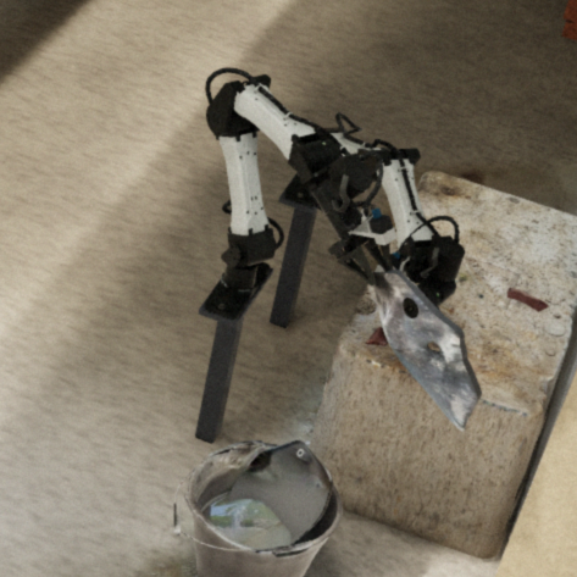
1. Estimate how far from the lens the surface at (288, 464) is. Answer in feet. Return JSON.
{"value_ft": 12.2}
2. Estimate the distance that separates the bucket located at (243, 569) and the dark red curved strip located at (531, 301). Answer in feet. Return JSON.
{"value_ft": 2.8}
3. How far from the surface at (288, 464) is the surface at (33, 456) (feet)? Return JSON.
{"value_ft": 1.8}
